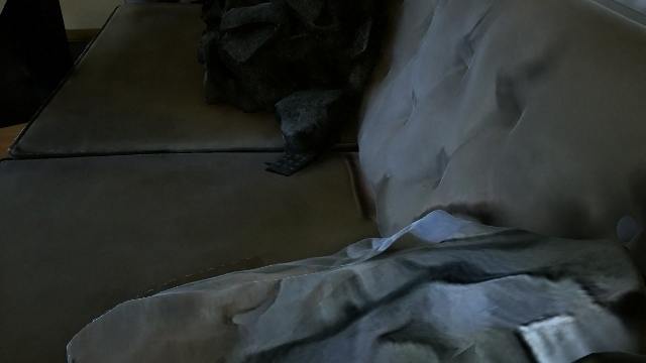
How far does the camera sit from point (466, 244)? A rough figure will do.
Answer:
44cm from the camera.
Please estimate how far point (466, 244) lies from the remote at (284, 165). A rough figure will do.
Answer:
That's roughly 41cm.
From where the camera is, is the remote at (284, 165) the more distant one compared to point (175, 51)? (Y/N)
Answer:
N
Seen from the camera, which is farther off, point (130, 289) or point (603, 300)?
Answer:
That's point (130, 289).
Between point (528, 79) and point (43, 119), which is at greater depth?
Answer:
I'd go with point (43, 119).
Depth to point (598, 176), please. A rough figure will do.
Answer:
It's about 36cm away.
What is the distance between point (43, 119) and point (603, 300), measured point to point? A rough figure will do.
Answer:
About 91cm apart.
